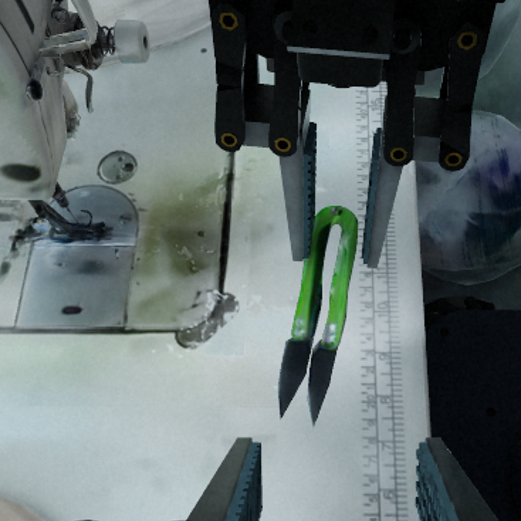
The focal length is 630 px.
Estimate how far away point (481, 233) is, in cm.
106.0
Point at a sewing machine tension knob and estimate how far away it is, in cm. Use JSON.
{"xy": [139, 50], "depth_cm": 29.1}
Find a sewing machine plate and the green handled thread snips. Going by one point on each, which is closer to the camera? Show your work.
Sewing machine plate: at (74, 277), depth ≈ 38.5 cm
Green handled thread snips: at (294, 354), depth ≈ 27.6 cm
Comparison: 27.6 < 38.5
Answer: green handled thread snips
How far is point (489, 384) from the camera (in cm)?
83.4
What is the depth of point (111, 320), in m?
0.374
